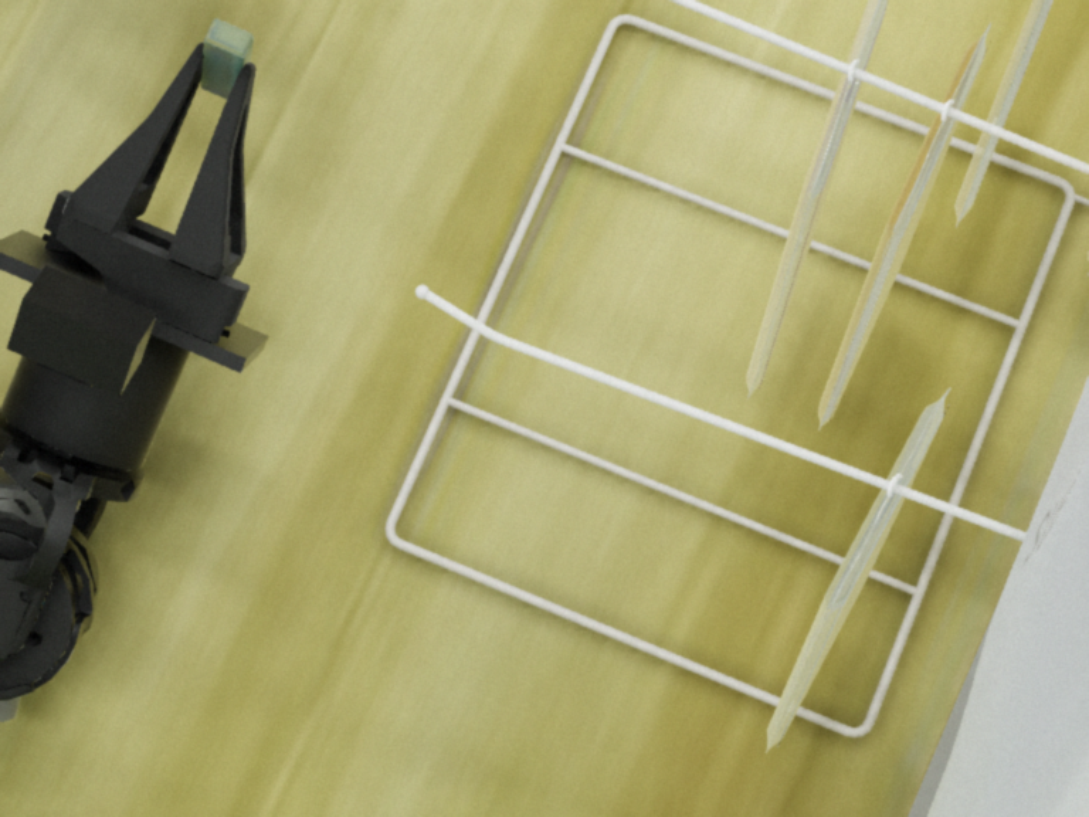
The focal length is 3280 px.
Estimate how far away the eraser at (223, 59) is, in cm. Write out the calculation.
Real size ≈ 1.6 cm
Opposite edges: (202, 50), (242, 67)
Apparent size = √((242 - 202)² + (67 - 50)²) = 43 px
Depth = focal length · real size / apparent size = 3280 · 1.6 / 43 = 122.0 cm
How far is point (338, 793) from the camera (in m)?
1.295
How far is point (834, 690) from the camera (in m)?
1.313
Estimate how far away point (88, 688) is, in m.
1.305
